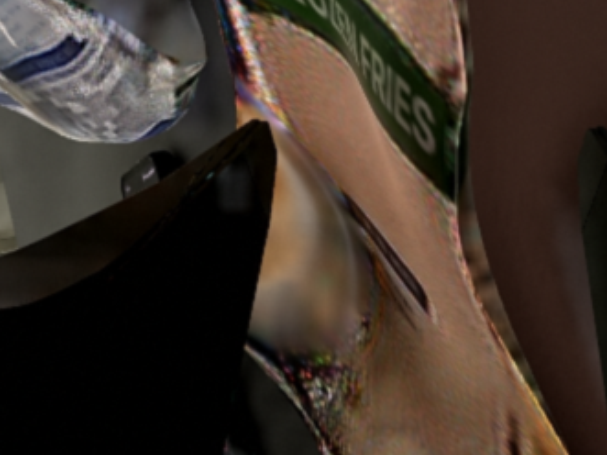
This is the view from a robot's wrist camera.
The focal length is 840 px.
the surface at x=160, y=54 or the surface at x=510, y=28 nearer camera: the surface at x=510, y=28
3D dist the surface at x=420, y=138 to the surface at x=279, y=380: 0.156 m
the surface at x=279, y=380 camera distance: 0.300 m
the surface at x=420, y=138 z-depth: 0.164 m
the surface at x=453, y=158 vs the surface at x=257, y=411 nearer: the surface at x=453, y=158
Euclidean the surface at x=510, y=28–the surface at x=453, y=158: 0.049 m
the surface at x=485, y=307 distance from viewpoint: 0.177 m
